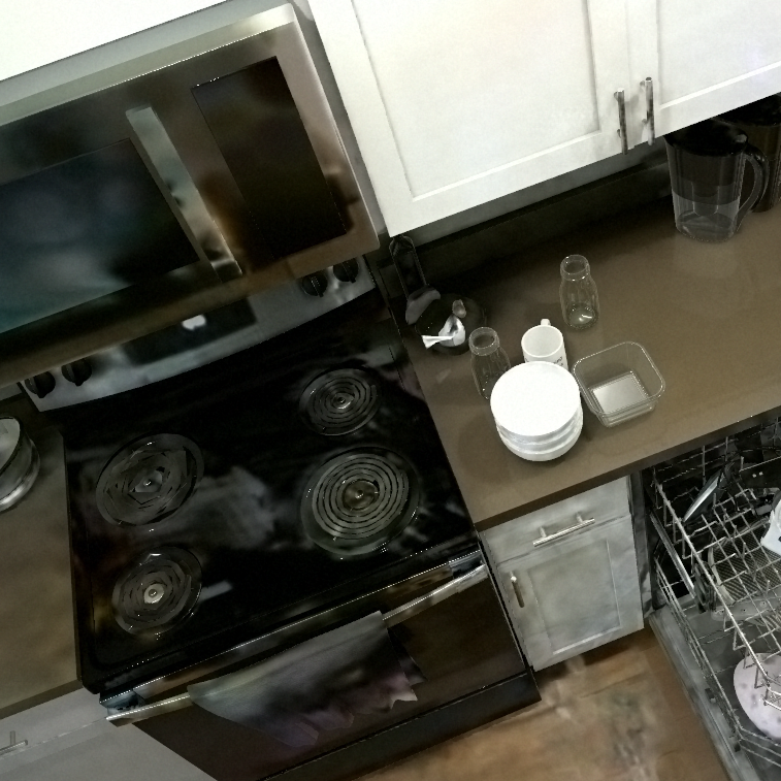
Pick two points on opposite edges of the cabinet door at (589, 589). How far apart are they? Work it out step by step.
Actual span ≈ 29.5 cm
Endpoints: (514, 618), (637, 571)
Apparent span = sqrt((637 - 514)^2 + (618 - 571)^2) = 132 px
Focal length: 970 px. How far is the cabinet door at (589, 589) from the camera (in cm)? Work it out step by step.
Distance = focal length * actual span / apparent span = 970 * 29.5 / 132 = 216.8 cm
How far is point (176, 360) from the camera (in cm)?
197.0
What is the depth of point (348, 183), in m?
1.446
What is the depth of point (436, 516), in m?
1.810
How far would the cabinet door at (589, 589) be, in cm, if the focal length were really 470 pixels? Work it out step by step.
Distance = focal length * actual span / apparent span = 470 * 29.5 / 132 = 105.0 cm
